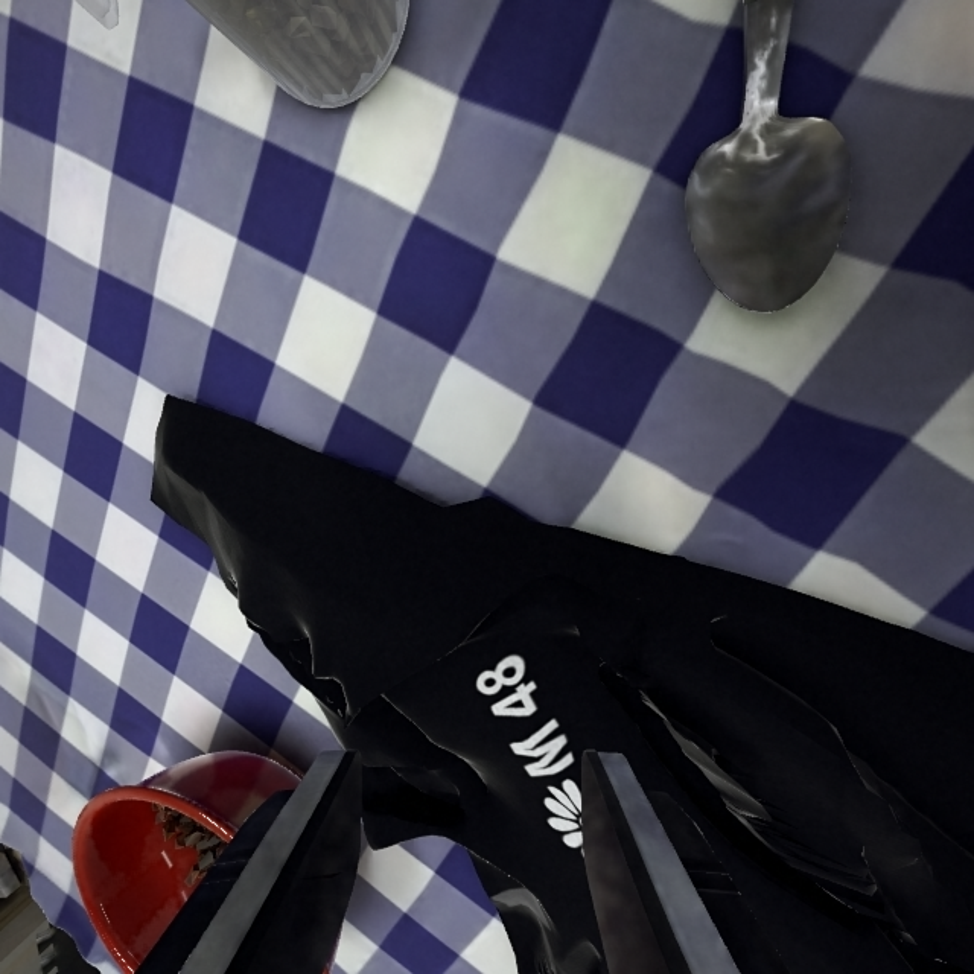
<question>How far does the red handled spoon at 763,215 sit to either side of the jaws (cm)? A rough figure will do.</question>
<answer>Right 9 cm.</answer>
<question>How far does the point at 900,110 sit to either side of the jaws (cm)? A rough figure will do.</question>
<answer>Right 13 cm.</answer>
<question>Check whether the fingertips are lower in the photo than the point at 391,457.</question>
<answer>Yes.</answer>
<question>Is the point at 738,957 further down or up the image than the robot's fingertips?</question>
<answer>Down.</answer>
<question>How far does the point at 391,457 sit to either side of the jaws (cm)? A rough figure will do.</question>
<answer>Left 4 cm.</answer>
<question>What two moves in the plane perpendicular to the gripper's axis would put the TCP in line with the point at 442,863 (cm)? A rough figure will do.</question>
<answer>Left 2 cm, down 16 cm.</answer>
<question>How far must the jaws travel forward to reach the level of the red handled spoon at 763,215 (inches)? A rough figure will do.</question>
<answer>About 2 in.</answer>
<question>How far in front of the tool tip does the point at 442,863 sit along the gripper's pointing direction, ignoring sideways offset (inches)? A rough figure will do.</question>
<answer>About 6 in.</answer>
